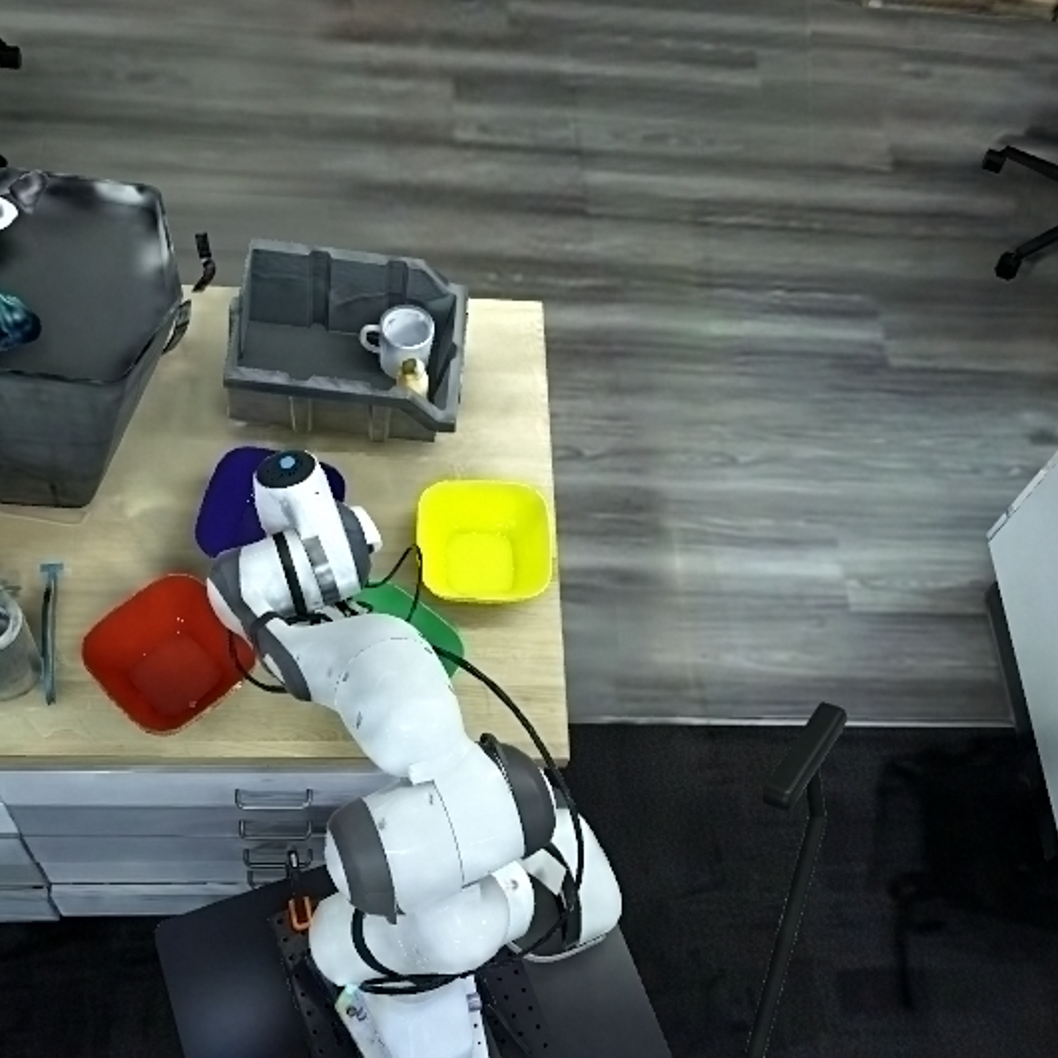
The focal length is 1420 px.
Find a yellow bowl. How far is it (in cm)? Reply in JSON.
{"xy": [489, 529], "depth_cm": 216.7}
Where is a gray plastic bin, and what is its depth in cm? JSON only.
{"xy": [271, 317], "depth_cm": 229.5}
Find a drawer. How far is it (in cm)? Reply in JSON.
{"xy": [273, 788], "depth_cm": 204.5}
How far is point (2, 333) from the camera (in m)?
1.876
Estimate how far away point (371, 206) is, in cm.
362.9
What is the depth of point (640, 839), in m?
2.869
